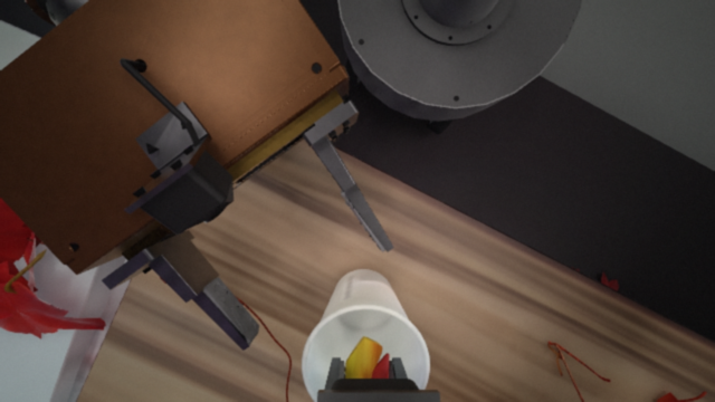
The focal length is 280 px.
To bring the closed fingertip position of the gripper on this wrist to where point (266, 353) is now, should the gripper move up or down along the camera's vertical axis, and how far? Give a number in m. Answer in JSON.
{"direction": "down", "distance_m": 0.044}

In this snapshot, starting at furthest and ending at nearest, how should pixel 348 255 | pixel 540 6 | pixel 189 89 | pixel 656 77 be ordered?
pixel 656 77, pixel 540 6, pixel 348 255, pixel 189 89

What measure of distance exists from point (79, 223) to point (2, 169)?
3.8cm

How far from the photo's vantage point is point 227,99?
0.12m

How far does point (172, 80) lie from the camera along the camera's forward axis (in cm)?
11.6

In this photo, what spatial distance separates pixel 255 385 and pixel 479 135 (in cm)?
96.5

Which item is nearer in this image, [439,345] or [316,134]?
[316,134]

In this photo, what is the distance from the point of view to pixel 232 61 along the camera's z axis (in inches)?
4.58

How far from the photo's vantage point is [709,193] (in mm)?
972

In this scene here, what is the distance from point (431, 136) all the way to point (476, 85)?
1.130 feet

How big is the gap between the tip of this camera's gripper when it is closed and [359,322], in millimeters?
90

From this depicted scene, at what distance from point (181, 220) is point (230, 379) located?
0.22 m

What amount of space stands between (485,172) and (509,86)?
0.40m

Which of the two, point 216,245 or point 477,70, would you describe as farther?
point 477,70

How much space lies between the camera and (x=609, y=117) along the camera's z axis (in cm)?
95.3

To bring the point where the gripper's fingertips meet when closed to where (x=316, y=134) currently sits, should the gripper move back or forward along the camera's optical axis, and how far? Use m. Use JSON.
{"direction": "back", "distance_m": 0.020}

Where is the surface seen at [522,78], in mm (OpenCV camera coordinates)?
(369, -274, 618)

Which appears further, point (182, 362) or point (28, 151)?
point (182, 362)

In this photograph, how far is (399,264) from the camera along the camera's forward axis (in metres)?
0.24

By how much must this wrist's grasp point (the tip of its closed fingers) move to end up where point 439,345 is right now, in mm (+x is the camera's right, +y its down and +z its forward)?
(67, 36, 97)

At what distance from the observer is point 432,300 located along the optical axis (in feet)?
0.78

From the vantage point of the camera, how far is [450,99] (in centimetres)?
62.3

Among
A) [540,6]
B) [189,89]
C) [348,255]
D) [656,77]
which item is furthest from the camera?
[656,77]

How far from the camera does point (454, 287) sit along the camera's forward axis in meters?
0.24

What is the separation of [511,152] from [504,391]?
89.4 centimetres

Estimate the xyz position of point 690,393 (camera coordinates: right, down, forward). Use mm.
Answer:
(294, 170, 244)

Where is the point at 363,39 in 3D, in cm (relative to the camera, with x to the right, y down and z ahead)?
(1.4, -35.9, 61.3)
